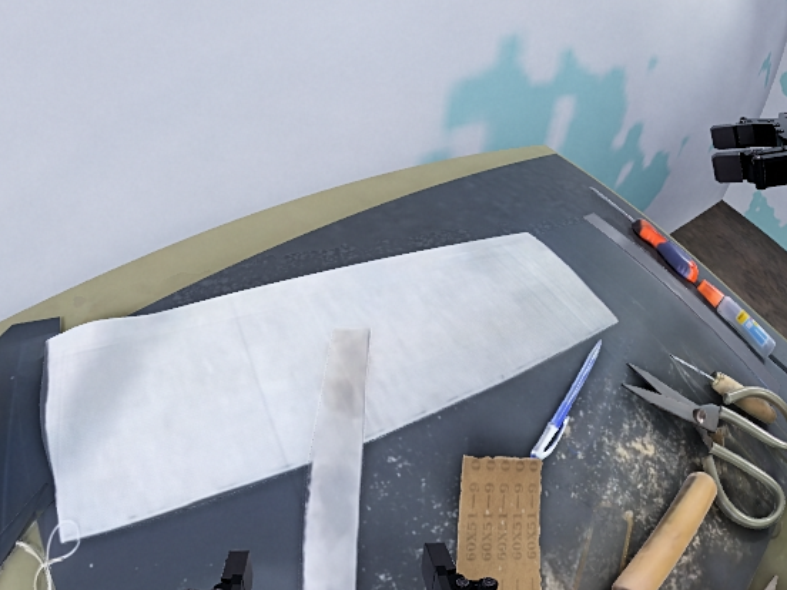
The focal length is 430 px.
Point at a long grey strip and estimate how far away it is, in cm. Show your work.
Pixel: (342, 473)
Edges: (306, 484), (360, 487)
Apparent size = sqrt((360 - 306)^2 + (487 - 484)^2) = 54 px
True size ≈ 3.6 cm
Depth = focal length * true size / apparent size = 430 * 3.6 / 54 = 28.7 cm
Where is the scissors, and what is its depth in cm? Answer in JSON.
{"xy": [662, 399], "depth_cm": 29.1}
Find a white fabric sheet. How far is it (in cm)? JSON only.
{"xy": [231, 376], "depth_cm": 33.0}
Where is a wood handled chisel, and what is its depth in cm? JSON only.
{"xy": [697, 503], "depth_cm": 21.5}
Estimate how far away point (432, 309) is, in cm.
36.5
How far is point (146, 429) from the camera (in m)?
0.30
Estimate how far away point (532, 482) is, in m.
0.26
